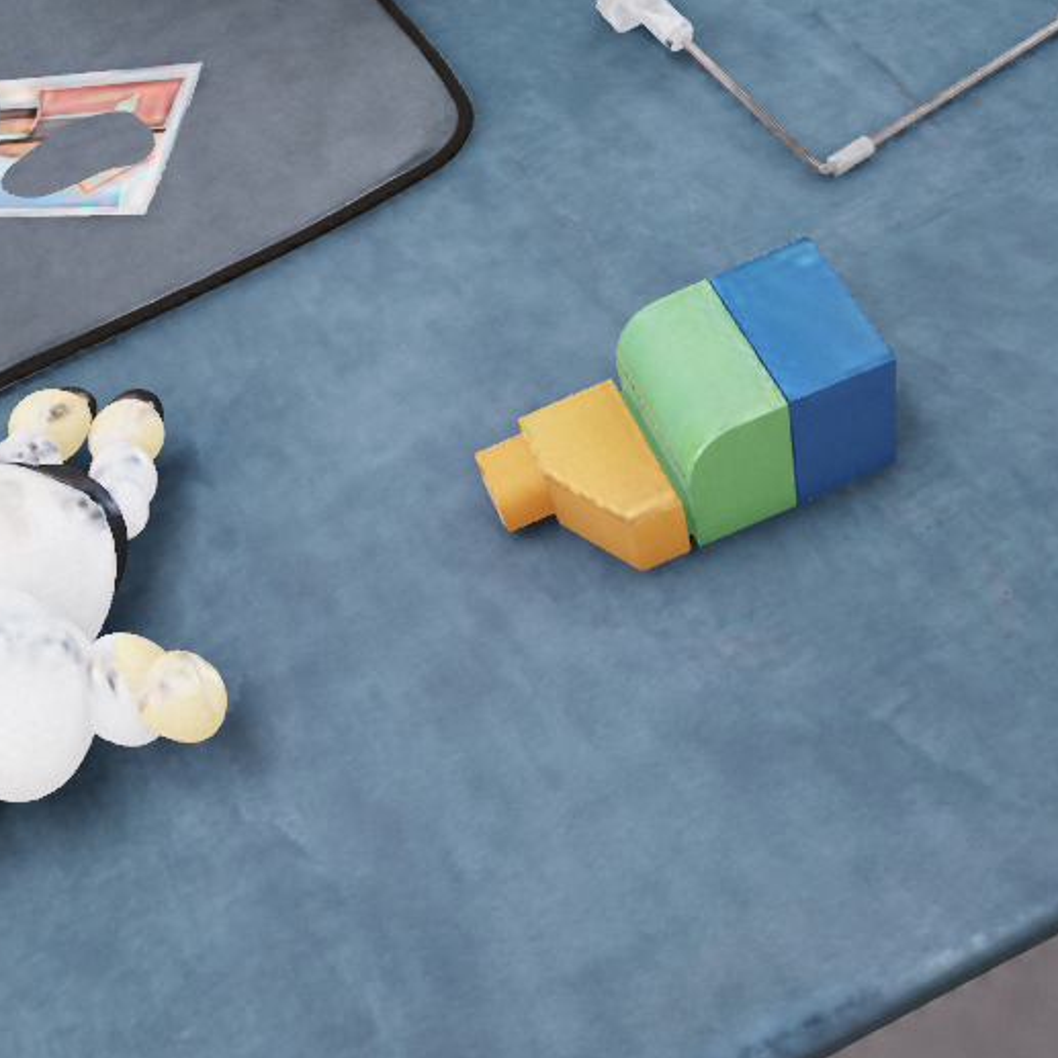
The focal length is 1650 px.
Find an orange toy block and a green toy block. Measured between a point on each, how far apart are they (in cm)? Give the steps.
Orange toy block: pixel (610, 469), depth: about 58.3 cm
Green toy block: pixel (729, 471), depth: about 56.0 cm
Gap in the image plane: about 3.6 cm
Depth gap = 58.3 - 56.0 = 2.3 cm
Total distance = sqrt(gap in the image plane^2 + depth gap^2) = sqrt(3.6^2 + 2.3^2) = 4.3 cm
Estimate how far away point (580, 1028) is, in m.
0.51
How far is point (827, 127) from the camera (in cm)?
68.5
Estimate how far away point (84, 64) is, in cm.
83.5
